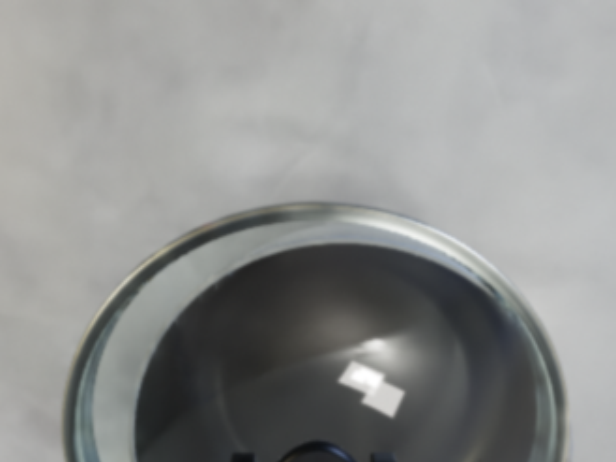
[request] point (450,238) vs point (266,178), which is further away
A) point (450,238)
B) point (266,178)
[reply] B
[request] How far apart are point (266,178) and point (62,202) in real space, point to point?
A) 41.2 cm
B) 82.6 cm
C) 10.2 cm
D) 20.5 cm
[reply] C
[request] what is distance of point (70,115) to the camera
A) 11.9 cm
B) 7.7 cm
C) 18.6 cm
D) 28.8 cm
[reply] D
[request] Could you work out the distance between point (34,17) and point (70,115)?
A) 0.8 cm
B) 2.5 cm
C) 4.5 cm
D) 1.4 cm
[reply] C
[request] Checking: how far is point (34,17) from my camera right now?
A) 28.6 cm
B) 13.8 cm
C) 6.7 cm
D) 59.0 cm
[reply] A
[request] How far from the camera would you say point (62,202) is?
A) 16.1 cm
B) 29.3 cm
C) 53.3 cm
[reply] B
